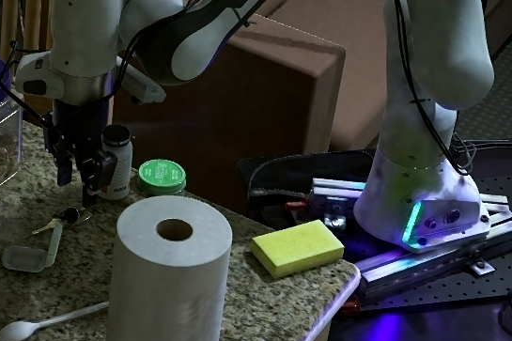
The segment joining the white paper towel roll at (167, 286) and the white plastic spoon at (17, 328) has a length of 34 cm.
